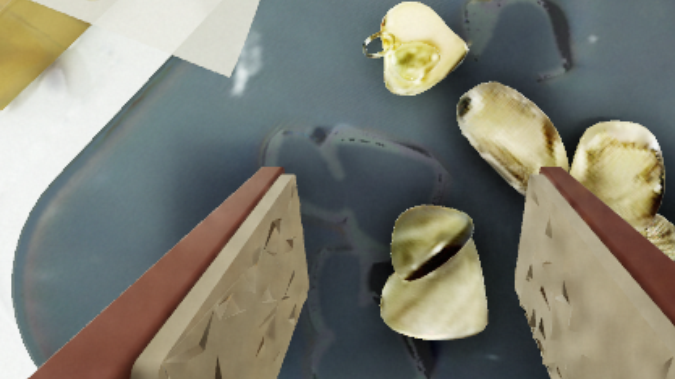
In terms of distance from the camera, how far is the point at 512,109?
8.1cm

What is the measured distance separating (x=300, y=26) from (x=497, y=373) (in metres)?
0.093

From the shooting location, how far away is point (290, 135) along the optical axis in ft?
0.318

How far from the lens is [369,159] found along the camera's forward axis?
9.3 cm

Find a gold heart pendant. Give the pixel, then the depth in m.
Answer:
(423, 51), 0.086 m

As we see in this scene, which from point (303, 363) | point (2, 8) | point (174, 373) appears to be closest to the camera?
point (174, 373)

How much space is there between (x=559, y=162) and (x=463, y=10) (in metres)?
0.042

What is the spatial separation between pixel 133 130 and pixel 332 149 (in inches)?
1.83

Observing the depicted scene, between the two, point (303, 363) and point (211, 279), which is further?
point (303, 363)

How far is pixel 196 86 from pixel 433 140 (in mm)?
57

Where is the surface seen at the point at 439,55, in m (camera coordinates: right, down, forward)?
(0.024, -0.030, 0.086)

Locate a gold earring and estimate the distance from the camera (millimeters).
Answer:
[447, 298], 86 millimeters

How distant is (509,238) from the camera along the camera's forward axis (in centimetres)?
8.7

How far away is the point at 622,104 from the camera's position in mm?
82

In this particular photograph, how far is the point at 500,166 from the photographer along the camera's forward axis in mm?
84

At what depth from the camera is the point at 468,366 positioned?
0.088m

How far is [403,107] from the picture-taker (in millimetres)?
92

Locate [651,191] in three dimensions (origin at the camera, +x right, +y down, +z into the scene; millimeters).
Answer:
(67, 0, 72)
